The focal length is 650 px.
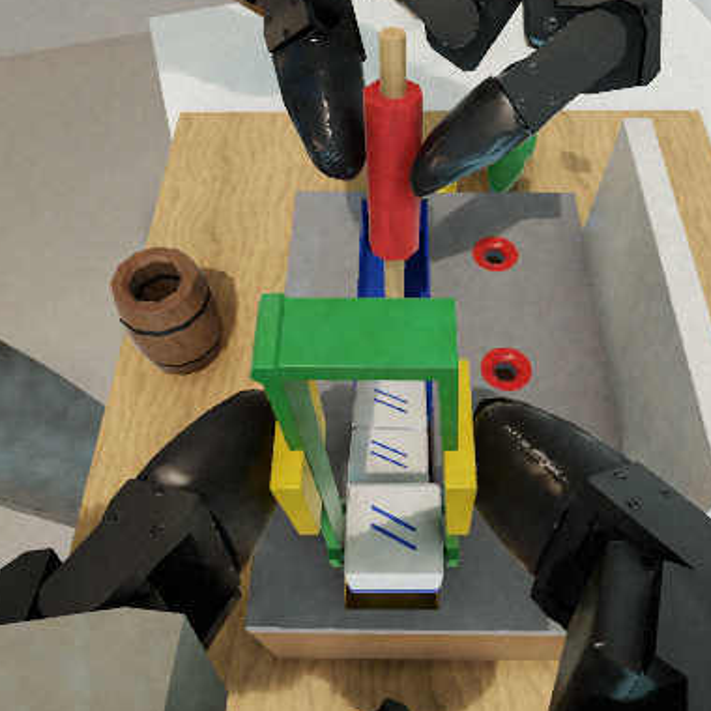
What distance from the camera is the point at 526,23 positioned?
0.142m

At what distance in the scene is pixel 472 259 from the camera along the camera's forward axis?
10.48 inches

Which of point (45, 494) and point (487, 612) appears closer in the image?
point (487, 612)

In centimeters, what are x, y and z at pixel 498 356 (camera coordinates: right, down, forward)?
(5.4, 0.0, 24.1)

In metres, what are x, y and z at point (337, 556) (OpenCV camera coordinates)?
(-0.005, 0.053, 0.170)

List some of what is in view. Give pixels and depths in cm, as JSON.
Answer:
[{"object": "light grey slab", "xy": [685, 388], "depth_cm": 17.2}, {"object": "barrel", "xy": [167, 292], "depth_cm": 31.4}, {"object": "white block", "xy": [382, 528], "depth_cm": 17.1}]

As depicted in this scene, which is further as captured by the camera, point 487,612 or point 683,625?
point 487,612

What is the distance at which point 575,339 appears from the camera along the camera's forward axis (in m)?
0.243

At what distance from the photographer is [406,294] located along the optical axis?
0.937 feet

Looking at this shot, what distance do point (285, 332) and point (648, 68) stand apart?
0.341 feet

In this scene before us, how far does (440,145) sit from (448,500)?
87mm

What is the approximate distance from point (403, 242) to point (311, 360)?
10.3 cm

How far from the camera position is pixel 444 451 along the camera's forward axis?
0.113m

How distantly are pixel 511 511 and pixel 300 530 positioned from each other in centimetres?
4.6

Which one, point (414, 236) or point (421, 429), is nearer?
point (414, 236)

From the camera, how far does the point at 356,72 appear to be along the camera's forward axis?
0.550 feet

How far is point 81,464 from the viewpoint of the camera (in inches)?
19.36

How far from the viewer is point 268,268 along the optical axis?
35.5 centimetres
